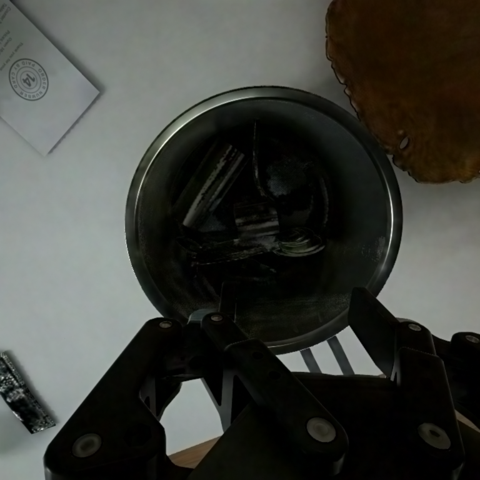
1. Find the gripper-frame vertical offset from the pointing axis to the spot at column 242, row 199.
For the arm to point straight at the spot at column 242, row 199, its up/down shift in gripper coordinates is 0.035 m up.
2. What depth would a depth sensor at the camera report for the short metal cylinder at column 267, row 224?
That's 0.265 m.
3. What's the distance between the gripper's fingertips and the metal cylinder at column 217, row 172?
About 0.127 m from the metal cylinder at column 217, row 172.
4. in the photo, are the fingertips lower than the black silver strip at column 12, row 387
No.
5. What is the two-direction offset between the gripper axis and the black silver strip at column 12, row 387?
You'd go 0.282 m to the left and 0.176 m down.
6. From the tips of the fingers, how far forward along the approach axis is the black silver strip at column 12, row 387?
0.133 m.
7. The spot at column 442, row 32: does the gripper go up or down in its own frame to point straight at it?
For pointing at the spot at column 442, row 32, the required vertical shift in the end effector's frame is up.
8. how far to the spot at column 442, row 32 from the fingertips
It measures 0.260 m.
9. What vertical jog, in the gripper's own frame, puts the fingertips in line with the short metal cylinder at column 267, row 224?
The gripper's vertical error to the short metal cylinder at column 267, row 224, expressed in its own frame, is 0.017 m up.
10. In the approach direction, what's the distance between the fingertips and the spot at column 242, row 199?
0.136 m from the fingertips.
